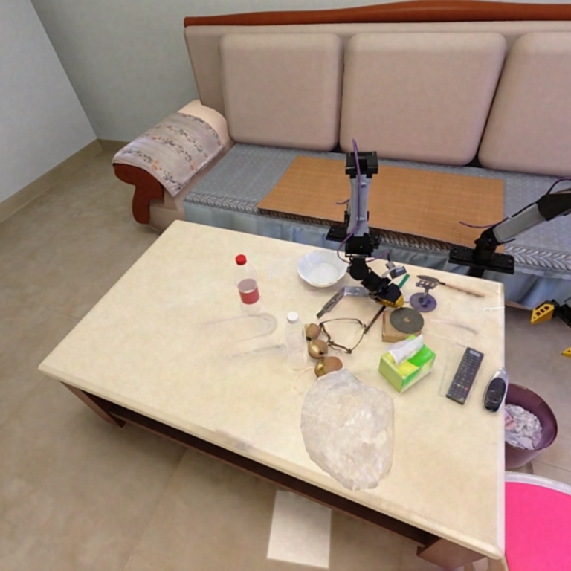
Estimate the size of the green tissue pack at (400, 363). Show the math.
Actual size ≈ 14.5 cm
Opposite edges: (383, 377), (426, 345)
Size in the image = √((426 − 383)² + (377 − 345)²) = 54 px
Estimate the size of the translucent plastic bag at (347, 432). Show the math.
Actual size ≈ 28.5 cm
Opposite edges: (347, 369), (347, 489)
Size in the image = 489 − 369 = 120 px
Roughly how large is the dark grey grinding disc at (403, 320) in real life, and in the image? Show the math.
Actual size ≈ 10.0 cm
Opposite edges: (389, 320), (423, 320)
Size in the image = 423 − 389 = 34 px
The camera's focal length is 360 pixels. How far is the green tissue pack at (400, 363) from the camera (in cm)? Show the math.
Distance = focal length × actual size ÷ size in the image = 360 × 14.5 ÷ 54 = 96.7 cm
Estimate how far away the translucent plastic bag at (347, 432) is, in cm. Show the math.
Distance = focal length × actual size ÷ size in the image = 360 × 28.5 ÷ 120 = 85.5 cm
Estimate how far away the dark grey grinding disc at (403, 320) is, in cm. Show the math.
Distance = focal length × actual size ÷ size in the image = 360 × 10.0 ÷ 34 = 105.9 cm
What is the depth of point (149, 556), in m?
1.146
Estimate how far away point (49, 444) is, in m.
1.425
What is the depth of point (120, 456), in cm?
136.8
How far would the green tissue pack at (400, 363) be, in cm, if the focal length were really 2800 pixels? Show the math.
Distance = focal length × actual size ÷ size in the image = 2800 × 14.5 ÷ 54 = 751.9 cm
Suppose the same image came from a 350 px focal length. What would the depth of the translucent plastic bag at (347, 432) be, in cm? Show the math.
Distance = focal length × actual size ÷ size in the image = 350 × 28.5 ÷ 120 = 83.1 cm
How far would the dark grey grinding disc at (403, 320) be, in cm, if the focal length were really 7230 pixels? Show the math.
Distance = focal length × actual size ÷ size in the image = 7230 × 10.0 ÷ 34 = 2126.5 cm
